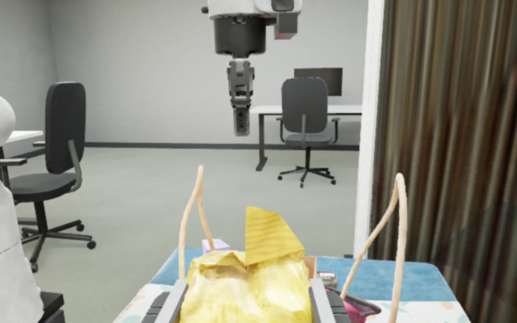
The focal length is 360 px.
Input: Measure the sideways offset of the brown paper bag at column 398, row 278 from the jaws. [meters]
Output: right by 0.072 m
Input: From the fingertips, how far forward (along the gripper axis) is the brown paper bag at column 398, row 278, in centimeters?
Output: 1.8 cm
